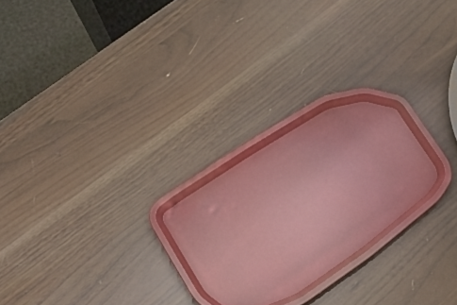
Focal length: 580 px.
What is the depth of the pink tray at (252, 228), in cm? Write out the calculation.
Physical span ≈ 25.9 cm
Opposite edges: (183, 281), (425, 126)
Apparent span = sqrt((425 - 183)^2 + (281 - 126)^2) = 287 px
Depth = focal length * physical span / apparent span = 580 * 25.9 / 287 = 52.3 cm
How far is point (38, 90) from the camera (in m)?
1.535
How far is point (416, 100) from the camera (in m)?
0.552
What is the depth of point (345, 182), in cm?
52.6
